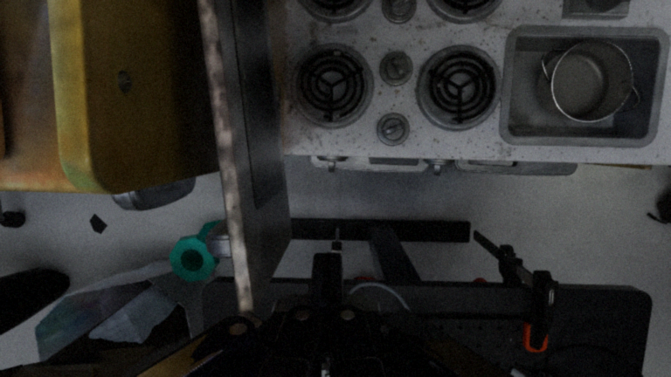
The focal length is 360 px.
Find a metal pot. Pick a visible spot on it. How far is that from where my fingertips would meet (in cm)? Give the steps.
Where the fingertips would meet: pixel (327, 273), depth ≈ 16.0 cm
Metal pot: pixel (584, 98), depth ≈ 63.5 cm
Forward = object depth − fingertip depth = 63.5 − 16.0 = 47.5 cm
Right of the fingertips ≈ 44.7 cm
Down from the fingertips ≈ -19.9 cm
Straight-line distance = √(forward² + right² + down²) = √(47.5² + 44.7² + (-19.9)²) = 68.2 cm
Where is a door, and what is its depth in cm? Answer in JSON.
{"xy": [255, 254], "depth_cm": 21.2}
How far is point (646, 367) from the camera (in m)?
1.238
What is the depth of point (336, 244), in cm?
53.8
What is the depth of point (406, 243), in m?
1.193
